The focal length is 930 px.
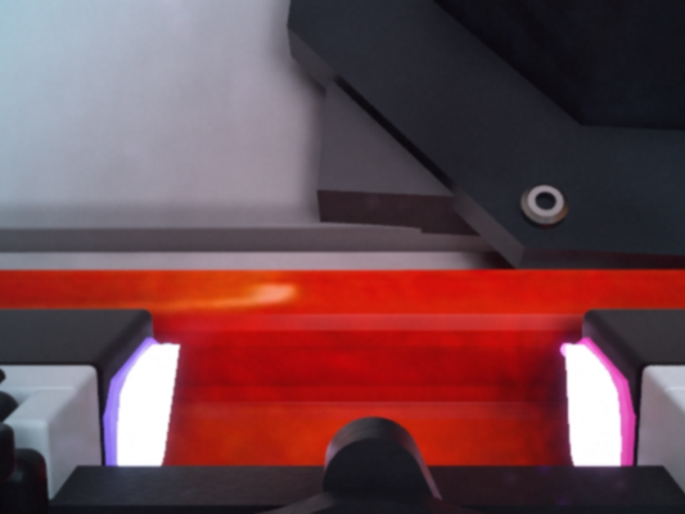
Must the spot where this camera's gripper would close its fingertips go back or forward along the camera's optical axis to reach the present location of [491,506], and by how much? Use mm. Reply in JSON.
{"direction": "back", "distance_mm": 53}

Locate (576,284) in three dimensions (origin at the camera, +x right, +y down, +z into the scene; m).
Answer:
(0.039, 0.005, 0.152)

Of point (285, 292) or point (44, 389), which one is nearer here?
point (44, 389)

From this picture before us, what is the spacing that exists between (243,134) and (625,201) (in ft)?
0.247

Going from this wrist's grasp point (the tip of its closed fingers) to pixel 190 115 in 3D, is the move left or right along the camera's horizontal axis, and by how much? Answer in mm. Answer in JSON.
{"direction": "left", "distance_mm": 36}

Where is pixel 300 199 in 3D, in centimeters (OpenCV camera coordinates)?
(-0.8, -1.1, 17.9)

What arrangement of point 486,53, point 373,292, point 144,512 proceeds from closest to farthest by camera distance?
1. point 144,512
2. point 373,292
3. point 486,53

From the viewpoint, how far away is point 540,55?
0.162 m

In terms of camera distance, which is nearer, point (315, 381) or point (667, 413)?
point (667, 413)

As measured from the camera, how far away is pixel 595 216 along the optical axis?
0.514 feet

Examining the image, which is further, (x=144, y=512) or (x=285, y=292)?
(x=285, y=292)

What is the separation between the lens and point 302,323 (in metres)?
0.151

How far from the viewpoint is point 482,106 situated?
0.168 metres

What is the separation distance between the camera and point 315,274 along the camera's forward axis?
0.154 m

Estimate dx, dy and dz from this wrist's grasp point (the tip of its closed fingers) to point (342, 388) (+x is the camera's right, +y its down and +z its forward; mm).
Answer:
(-5, 1, 15)

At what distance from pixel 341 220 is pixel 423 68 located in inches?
1.27

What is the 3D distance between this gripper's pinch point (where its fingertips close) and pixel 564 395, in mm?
37

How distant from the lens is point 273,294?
0.152 m

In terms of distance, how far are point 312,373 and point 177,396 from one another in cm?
2.4

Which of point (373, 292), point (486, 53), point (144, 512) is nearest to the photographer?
point (144, 512)

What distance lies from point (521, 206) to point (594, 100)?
23 mm

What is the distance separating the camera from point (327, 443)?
15.9 centimetres

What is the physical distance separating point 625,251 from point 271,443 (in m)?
0.068

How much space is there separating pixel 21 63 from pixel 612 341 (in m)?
0.136

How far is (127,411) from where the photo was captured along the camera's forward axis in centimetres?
11.8

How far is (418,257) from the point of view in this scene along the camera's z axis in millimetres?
182

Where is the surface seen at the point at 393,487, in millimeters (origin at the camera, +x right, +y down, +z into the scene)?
(4, 19, 78)
